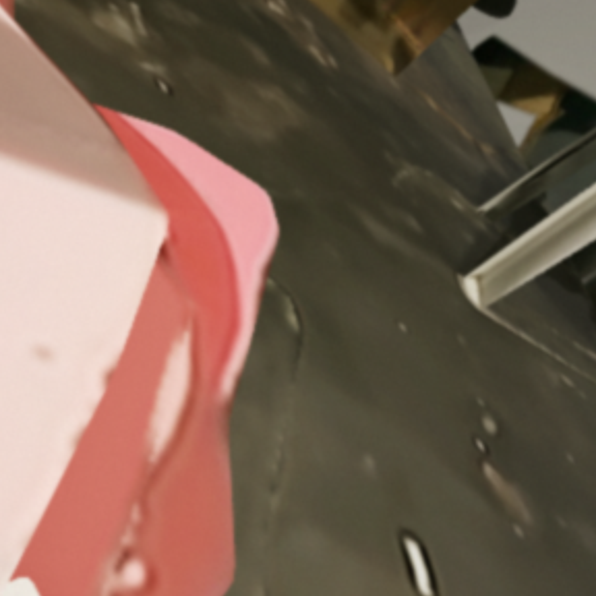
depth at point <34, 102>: 310 millimetres
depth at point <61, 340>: 250 millimetres
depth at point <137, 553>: 267 millimetres
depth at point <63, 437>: 230 millimetres
